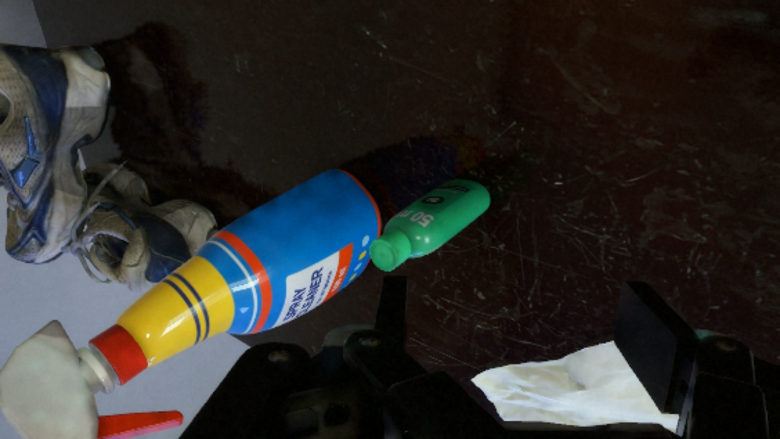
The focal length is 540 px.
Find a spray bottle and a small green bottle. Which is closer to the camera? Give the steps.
Spray bottle: at (324, 220), depth ~ 40.0 cm
Small green bottle: at (425, 223), depth ~ 33.6 cm
Compare the depths: 33.6 < 40.0
Closer to the camera: small green bottle
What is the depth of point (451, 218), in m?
0.35
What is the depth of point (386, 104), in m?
0.40
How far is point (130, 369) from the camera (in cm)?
32.3
